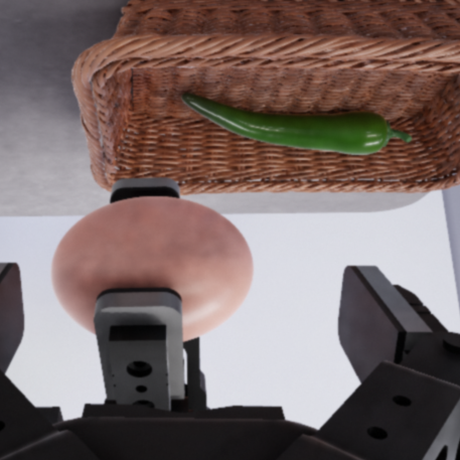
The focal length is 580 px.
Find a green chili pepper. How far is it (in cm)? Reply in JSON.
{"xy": [355, 137], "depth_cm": 42.4}
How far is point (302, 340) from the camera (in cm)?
137.9
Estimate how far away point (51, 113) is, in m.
0.468
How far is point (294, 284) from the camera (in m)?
1.415
